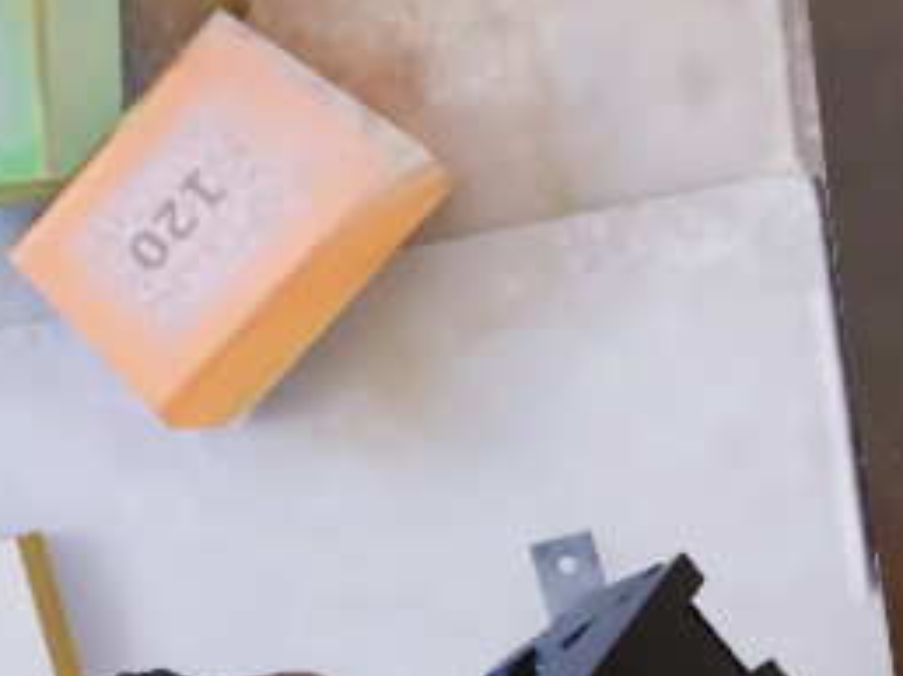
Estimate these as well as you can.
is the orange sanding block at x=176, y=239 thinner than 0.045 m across no
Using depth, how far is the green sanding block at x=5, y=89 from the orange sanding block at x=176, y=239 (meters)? approximately 0.064 m
